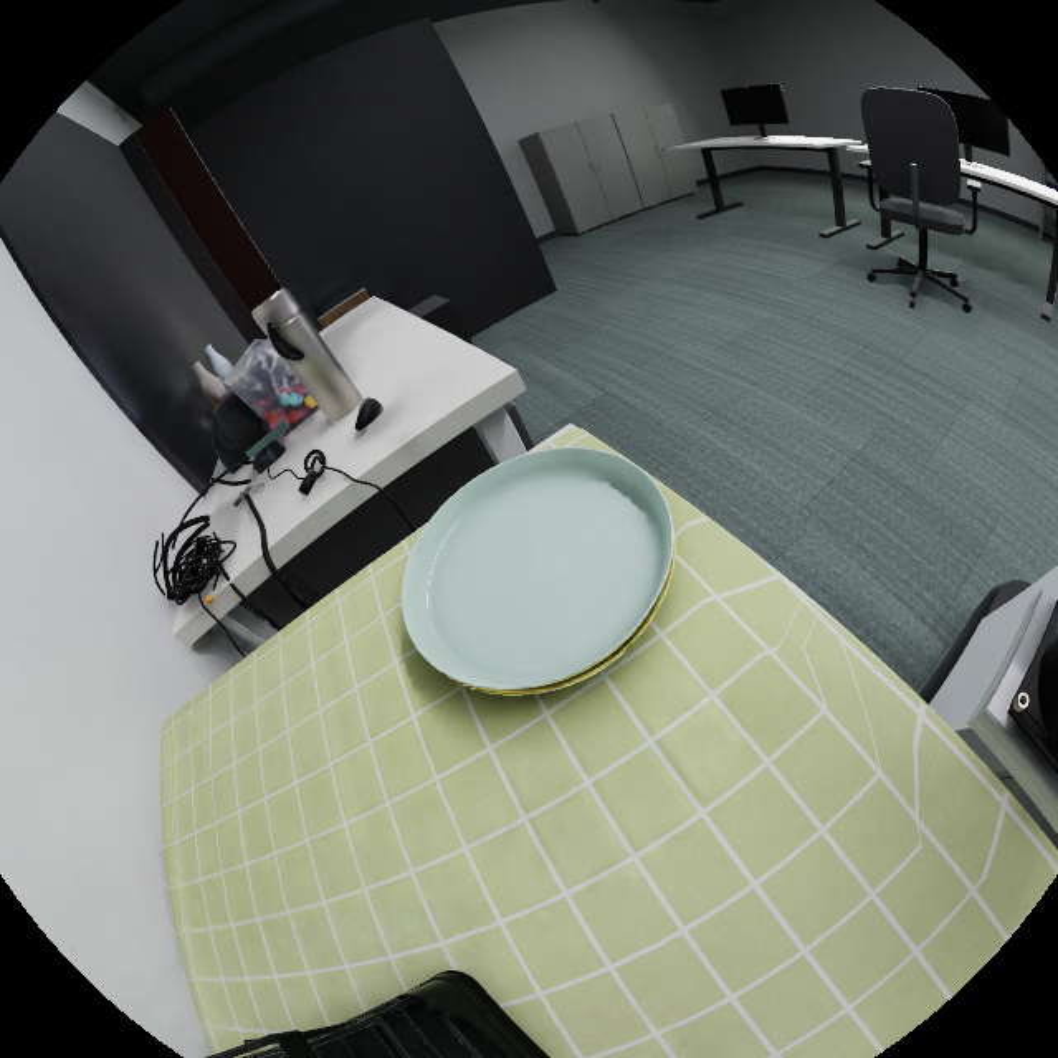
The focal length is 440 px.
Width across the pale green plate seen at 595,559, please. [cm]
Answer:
18.4 cm or so.
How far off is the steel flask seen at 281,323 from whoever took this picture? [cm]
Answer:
Depth: 50.3 cm.
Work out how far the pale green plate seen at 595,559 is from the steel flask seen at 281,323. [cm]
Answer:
Just about 55.5 cm.
